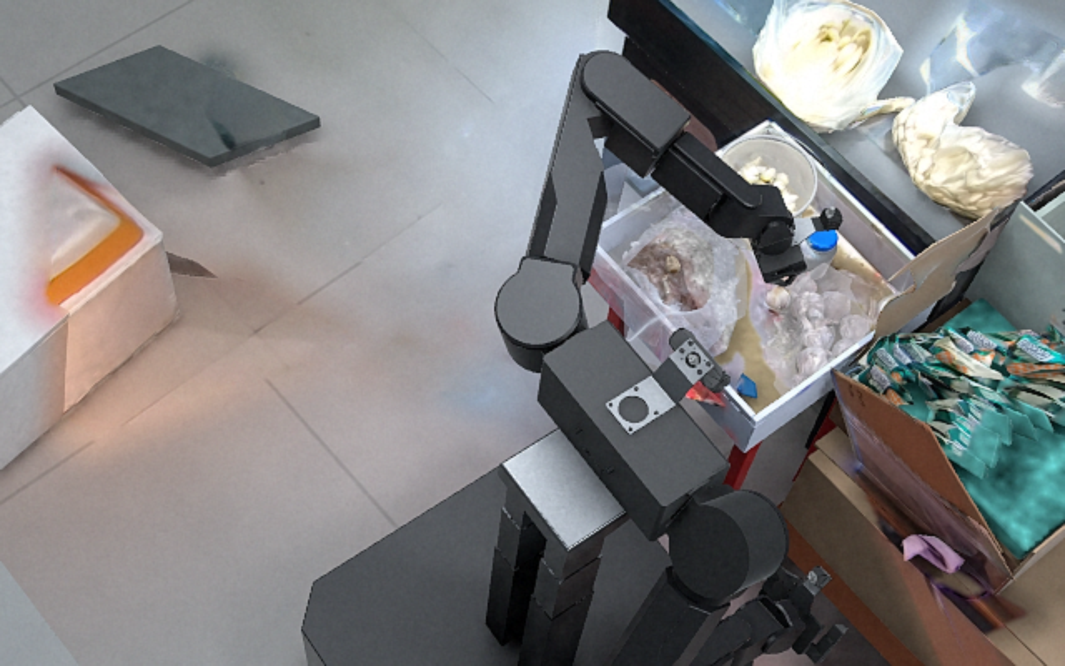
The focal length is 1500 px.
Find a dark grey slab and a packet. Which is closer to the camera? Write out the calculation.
Dark grey slab: pixel (220, 127), depth ≈ 327.3 cm
Packet: pixel (964, 347), depth ≈ 227.5 cm
Compare the depths: 227.5 < 327.3
Closer: packet
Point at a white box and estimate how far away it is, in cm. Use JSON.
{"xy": [104, 345], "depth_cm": 295.4}
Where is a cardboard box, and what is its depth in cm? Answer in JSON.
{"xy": [887, 438], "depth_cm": 225.7}
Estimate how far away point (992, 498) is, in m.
2.215
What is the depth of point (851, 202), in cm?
244.0
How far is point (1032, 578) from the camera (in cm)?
231.1
